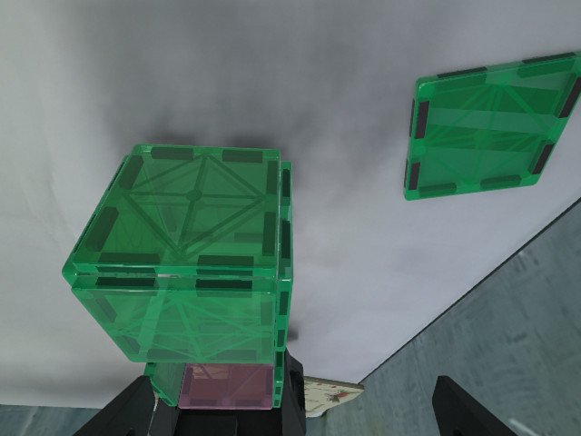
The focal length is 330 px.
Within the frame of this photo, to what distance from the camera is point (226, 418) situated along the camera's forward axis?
0.292 metres

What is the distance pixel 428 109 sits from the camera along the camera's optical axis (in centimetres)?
15.4

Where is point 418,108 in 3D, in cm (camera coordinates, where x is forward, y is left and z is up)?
(15.3, -6.0, 5.1)

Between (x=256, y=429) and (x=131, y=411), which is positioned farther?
(x=256, y=429)

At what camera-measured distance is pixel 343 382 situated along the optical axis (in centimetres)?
47.1

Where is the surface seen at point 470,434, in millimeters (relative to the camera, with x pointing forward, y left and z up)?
(92, -51, -61)

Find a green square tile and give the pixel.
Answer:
[509,107]

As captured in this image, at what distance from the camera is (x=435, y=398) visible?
0.114m

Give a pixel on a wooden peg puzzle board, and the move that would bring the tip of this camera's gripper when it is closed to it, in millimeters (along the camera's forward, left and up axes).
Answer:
(314, 391), offset (367, -34, -195)

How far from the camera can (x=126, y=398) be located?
0.098 m

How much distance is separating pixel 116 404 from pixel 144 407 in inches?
0.63

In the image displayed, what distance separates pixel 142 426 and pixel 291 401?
188mm

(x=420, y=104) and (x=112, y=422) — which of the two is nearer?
(x=112, y=422)

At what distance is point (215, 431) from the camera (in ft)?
0.927

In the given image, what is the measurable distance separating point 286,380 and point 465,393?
189 millimetres

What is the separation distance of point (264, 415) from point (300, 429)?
0.178 feet

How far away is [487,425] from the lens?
8.6 cm

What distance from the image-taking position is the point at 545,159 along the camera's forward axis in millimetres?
175

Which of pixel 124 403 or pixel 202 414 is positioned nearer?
pixel 124 403
